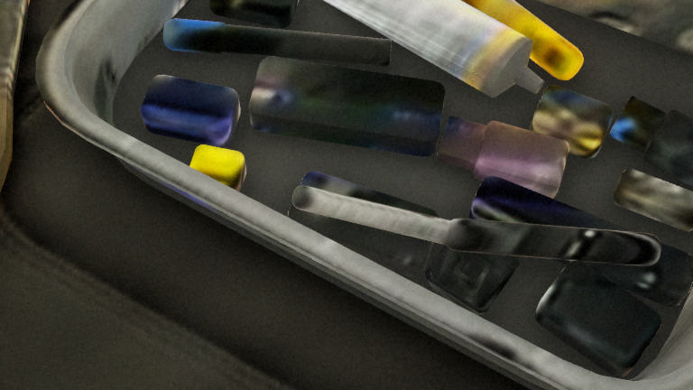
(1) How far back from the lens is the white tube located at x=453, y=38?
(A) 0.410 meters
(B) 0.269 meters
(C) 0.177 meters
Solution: B
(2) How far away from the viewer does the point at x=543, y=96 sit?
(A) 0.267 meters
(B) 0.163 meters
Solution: A
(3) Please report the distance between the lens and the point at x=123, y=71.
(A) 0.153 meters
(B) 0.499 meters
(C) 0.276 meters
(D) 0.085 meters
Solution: C
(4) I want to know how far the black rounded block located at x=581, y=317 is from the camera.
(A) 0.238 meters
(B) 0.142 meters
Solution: A
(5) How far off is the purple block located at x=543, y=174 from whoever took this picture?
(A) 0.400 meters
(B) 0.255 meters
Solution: B
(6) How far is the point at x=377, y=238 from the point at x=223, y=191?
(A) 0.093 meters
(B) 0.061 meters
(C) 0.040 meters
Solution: C
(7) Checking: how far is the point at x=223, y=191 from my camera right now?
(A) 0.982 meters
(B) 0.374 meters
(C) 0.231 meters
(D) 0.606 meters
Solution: C
